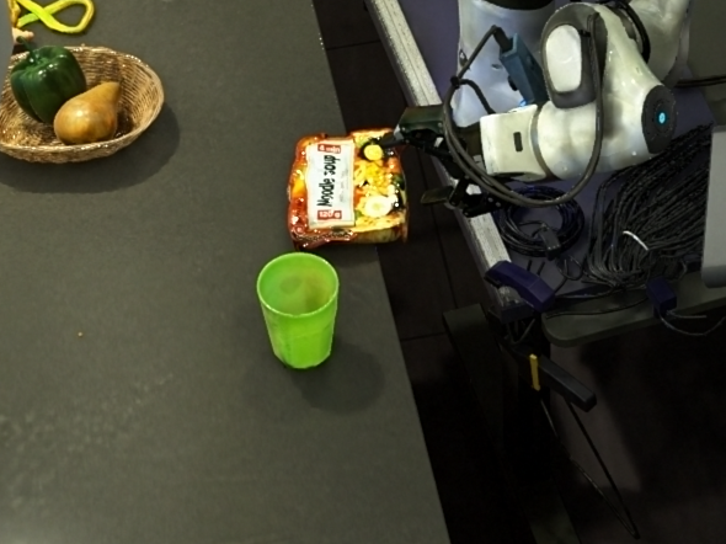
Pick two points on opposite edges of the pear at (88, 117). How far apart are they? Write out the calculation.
True size: about 7.6 cm
Edges: (54, 130), (116, 108)
Size in pixels = sqrt((116 - 54)^2 + (130 - 108)^2) = 66 px
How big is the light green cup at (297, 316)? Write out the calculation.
True size: about 12.8 cm
Edges: (297, 252), (297, 367)
Size in pixels = 367 - 252 = 115 px
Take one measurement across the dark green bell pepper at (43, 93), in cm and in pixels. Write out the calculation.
True size: about 9.0 cm
Edges: (36, 121), (56, 46)
Size in pixels = sqrt((56 - 36)^2 + (121 - 46)^2) = 78 px
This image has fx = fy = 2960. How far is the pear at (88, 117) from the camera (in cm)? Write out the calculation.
Depth = focal length * true size / size in pixels = 2960 * 7.6 / 66 = 340.8 cm
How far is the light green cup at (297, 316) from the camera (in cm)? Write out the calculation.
Depth = focal length * true size / size in pixels = 2960 * 12.8 / 115 = 329.5 cm
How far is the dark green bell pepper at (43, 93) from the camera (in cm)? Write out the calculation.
Depth = focal length * true size / size in pixels = 2960 * 9.0 / 78 = 341.5 cm
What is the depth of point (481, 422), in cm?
427.8
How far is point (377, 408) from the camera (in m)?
3.176
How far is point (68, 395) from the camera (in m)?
3.205
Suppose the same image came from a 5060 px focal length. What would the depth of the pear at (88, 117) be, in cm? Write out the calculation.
Depth = focal length * true size / size in pixels = 5060 * 7.6 / 66 = 582.7 cm
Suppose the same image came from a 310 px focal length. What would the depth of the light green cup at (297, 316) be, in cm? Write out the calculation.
Depth = focal length * true size / size in pixels = 310 * 12.8 / 115 = 34.5 cm
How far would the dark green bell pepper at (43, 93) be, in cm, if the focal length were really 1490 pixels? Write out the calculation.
Depth = focal length * true size / size in pixels = 1490 * 9.0 / 78 = 171.9 cm
